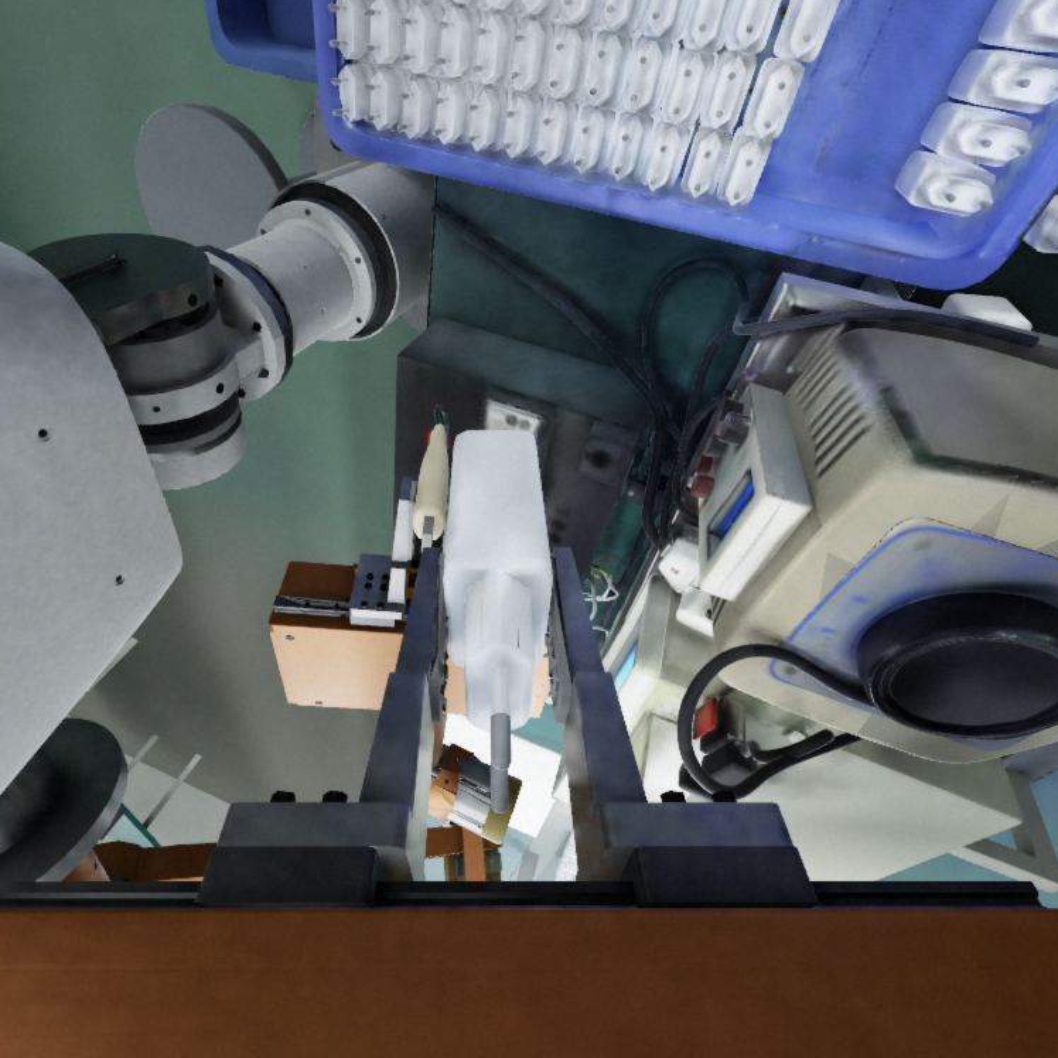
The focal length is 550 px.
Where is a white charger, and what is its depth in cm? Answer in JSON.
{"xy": [501, 613], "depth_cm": 10.9}
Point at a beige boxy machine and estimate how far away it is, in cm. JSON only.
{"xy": [857, 531], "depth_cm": 25.7}
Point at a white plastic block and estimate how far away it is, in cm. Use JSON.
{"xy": [1031, 17], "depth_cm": 28.6}
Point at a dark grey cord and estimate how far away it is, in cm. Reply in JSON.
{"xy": [852, 314], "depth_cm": 33.2}
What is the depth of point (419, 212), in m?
0.599
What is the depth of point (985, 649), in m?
0.254
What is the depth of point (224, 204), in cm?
91.8
